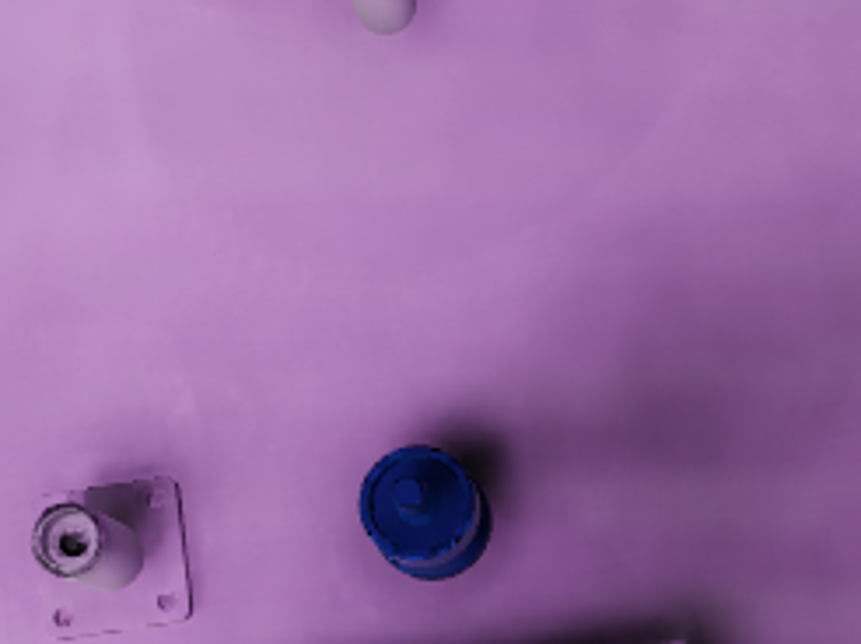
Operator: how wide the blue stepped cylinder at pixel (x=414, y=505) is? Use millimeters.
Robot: Probably around 13mm.
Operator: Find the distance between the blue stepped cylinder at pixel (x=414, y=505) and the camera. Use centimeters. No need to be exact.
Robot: The camera is 20cm from the blue stepped cylinder at pixel (x=414, y=505).
